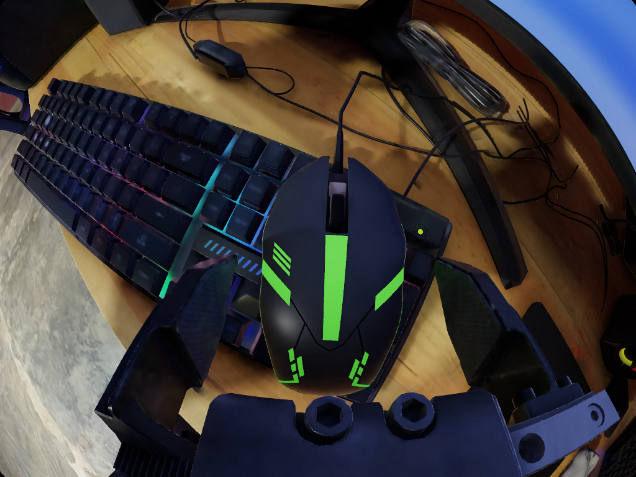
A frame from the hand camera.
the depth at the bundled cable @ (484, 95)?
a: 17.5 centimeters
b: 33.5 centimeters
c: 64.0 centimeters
a

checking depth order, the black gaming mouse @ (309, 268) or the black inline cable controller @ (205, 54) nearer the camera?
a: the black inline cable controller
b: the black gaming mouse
b

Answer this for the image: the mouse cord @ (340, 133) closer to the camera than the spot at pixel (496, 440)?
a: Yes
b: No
b

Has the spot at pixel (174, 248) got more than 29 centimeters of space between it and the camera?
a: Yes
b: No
b

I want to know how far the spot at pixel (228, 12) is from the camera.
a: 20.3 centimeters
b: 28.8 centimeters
a

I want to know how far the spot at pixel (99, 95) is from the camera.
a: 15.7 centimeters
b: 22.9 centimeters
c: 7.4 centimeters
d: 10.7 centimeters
a

